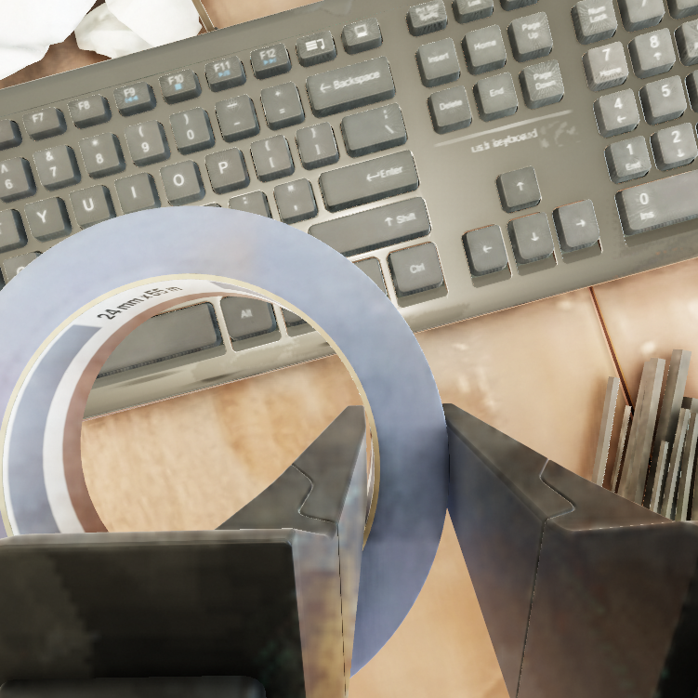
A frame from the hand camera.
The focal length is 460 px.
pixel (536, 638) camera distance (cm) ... 6.2
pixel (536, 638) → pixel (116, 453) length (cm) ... 19.0
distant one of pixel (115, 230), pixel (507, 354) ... pixel (507, 354)
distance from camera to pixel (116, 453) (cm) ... 20.2
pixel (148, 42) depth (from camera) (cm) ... 20.0
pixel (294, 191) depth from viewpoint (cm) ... 18.4
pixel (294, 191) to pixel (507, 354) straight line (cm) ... 11.4
